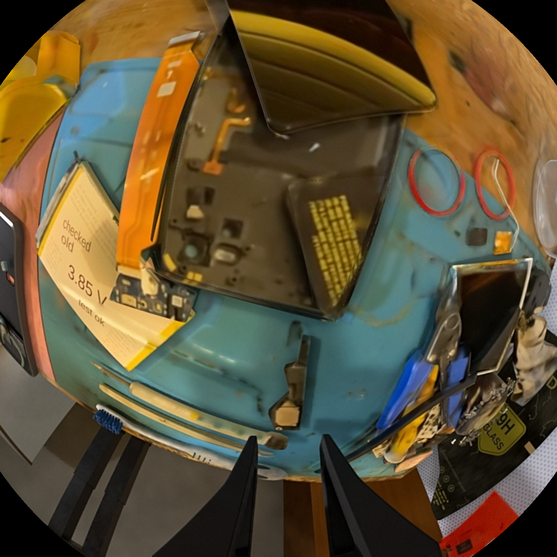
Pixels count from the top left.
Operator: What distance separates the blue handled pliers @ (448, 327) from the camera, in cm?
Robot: I'd estimate 8.8 cm.
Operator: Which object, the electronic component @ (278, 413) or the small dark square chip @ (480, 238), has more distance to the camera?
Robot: The electronic component, it's more distant.
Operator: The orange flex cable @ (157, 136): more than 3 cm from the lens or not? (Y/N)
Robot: Y
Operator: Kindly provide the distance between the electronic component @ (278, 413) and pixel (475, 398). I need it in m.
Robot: roughly 0.121 m
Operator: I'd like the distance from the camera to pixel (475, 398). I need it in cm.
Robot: 9.2 cm from the camera.
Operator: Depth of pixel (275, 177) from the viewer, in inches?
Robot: Estimated at 3.0 in.
